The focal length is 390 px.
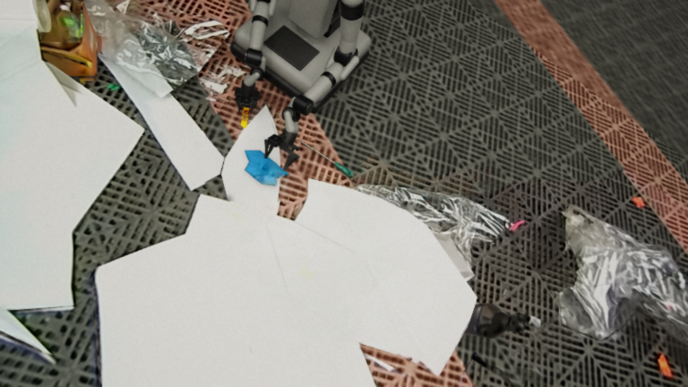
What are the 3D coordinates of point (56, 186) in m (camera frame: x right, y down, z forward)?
(-1.009, -0.024, 1.356)

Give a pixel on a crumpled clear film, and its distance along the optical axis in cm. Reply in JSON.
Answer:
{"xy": [460, 210], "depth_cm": 181.5}

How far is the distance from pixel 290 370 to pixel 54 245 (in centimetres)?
90.8

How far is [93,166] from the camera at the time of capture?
4.675ft

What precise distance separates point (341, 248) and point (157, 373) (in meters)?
0.760

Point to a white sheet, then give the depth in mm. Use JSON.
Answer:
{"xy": [374, 285], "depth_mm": 1527}

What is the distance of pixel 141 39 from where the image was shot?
1.623m

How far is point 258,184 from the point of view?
1601mm

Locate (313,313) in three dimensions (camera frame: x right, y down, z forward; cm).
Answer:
(-11.4, 45.3, 146.2)

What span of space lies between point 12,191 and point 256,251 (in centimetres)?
83.3

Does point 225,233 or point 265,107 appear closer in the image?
point 225,233

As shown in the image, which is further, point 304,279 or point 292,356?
point 304,279

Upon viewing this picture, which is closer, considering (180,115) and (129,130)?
(129,130)

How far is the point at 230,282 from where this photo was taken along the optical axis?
1.420m

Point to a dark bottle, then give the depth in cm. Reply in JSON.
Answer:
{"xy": [484, 322], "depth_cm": 146.6}

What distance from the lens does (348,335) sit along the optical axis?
4.815 ft

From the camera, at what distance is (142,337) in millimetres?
1281

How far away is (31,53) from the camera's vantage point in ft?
4.419

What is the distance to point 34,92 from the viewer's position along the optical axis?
4.490 feet

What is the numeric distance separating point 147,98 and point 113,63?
0.718ft

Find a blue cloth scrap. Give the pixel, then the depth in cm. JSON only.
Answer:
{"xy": [267, 167], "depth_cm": 159.8}
